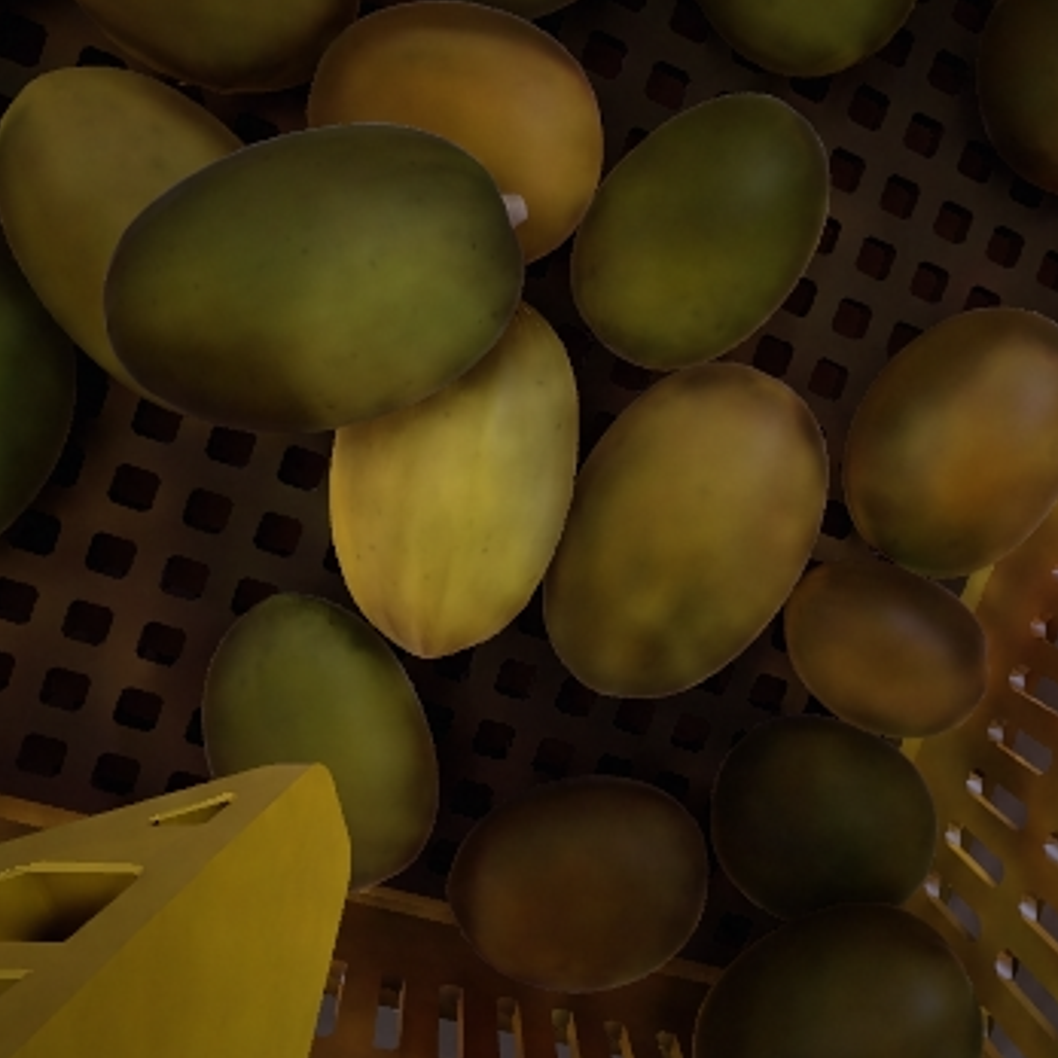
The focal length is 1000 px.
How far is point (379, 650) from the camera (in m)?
0.253
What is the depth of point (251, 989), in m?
0.078
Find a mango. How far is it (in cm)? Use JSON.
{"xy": [922, 440], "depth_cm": 26.1}
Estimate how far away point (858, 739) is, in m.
0.282
